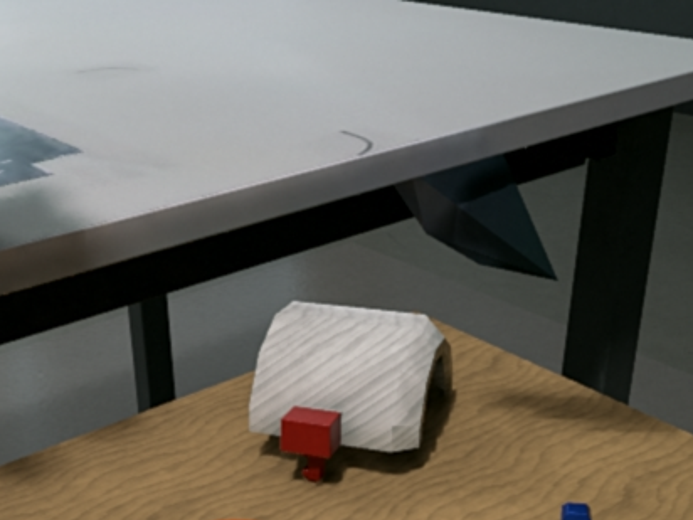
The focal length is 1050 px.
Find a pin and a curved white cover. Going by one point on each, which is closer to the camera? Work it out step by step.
Pin: at (576, 517), depth ≈ 32.5 cm
Curved white cover: at (347, 397), depth ≈ 40.8 cm
Depths: 32.5 < 40.8
Answer: pin
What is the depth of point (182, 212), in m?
0.448
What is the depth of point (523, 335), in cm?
204.6
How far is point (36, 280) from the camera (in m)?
0.416
